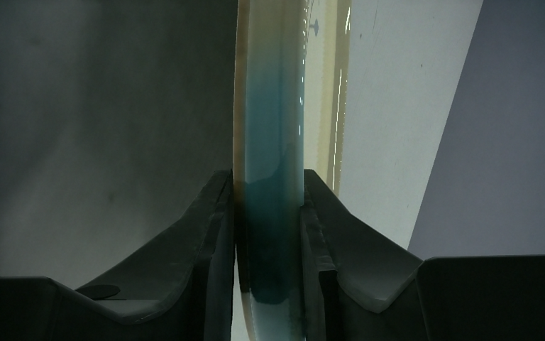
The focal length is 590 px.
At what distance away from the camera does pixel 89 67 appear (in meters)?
0.17

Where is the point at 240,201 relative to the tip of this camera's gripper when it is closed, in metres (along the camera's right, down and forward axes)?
(-0.005, 0.008, -0.019)

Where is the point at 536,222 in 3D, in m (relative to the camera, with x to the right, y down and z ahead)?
(0.294, 0.057, 0.656)

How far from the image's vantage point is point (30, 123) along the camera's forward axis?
0.15 m

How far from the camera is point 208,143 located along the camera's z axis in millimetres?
232

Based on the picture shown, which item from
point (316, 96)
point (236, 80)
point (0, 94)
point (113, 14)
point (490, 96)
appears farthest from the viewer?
point (490, 96)

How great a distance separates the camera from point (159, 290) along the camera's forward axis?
0.250 feet

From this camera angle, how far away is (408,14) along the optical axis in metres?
0.45

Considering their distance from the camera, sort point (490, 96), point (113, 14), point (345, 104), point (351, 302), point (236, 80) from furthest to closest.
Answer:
point (490, 96)
point (345, 104)
point (113, 14)
point (236, 80)
point (351, 302)

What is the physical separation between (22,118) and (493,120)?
2.141ft

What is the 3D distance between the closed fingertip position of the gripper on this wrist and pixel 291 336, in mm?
41

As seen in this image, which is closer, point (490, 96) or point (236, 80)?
point (236, 80)

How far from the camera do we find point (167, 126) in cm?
20.4

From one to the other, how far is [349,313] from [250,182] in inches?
2.13

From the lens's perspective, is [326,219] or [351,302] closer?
[351,302]

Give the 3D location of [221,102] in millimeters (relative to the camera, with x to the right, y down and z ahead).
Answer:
(-20, -27, 233)

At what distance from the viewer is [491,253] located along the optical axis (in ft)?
2.17

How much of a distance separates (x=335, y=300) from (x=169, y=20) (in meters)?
0.14

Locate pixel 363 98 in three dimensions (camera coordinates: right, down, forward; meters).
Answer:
(0.062, -0.049, 0.399)

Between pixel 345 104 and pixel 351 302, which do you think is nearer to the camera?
pixel 351 302

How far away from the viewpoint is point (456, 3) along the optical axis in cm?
60.6

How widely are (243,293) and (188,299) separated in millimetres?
55

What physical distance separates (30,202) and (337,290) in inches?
4.20

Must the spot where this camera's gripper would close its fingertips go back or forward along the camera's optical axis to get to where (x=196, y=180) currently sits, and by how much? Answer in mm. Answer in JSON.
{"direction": "forward", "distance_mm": 87}

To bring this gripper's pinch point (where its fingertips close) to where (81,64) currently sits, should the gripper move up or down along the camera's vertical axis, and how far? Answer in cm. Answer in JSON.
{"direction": "up", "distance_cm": 2.8}

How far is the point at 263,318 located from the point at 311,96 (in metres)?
0.08

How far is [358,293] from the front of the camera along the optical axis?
6.4cm
